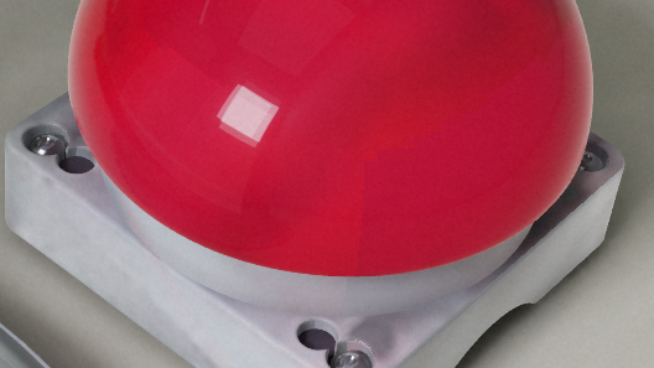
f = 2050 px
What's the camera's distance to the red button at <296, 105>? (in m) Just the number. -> 0.315
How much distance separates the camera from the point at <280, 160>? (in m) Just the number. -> 0.315
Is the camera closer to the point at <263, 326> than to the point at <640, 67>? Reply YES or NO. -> YES.
